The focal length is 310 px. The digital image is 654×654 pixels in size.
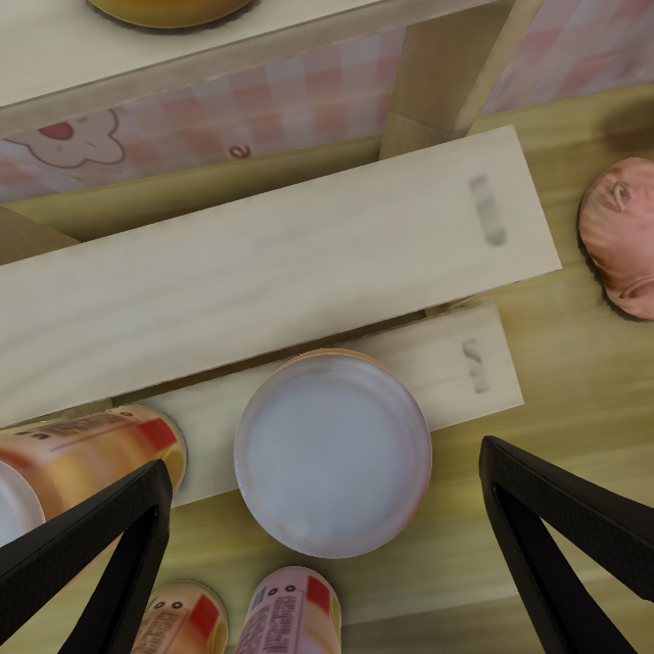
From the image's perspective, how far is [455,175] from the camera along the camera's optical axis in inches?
5.34

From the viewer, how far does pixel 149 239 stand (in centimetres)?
13.7

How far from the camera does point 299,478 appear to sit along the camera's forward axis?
0.314 feet

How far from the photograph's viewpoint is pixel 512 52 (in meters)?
0.105

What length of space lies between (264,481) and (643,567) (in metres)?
0.083

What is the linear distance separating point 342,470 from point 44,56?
135 mm

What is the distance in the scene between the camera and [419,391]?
0.186 metres

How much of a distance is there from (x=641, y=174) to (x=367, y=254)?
0.741ft

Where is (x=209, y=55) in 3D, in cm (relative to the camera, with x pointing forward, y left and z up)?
(7.9, 2.9, 6.8)

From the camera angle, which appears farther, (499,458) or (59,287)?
(59,287)

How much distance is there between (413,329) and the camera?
0.623 ft

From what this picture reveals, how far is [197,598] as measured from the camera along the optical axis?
0.212 m

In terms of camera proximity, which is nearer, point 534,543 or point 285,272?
point 534,543

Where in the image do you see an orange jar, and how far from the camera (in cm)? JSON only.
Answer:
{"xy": [314, 476], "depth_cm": 9.6}

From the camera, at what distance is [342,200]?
13.6 centimetres

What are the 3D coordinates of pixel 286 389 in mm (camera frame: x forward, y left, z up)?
(99, 13, -20)

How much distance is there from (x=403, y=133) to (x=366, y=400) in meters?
0.170

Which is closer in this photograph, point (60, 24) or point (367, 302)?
point (60, 24)
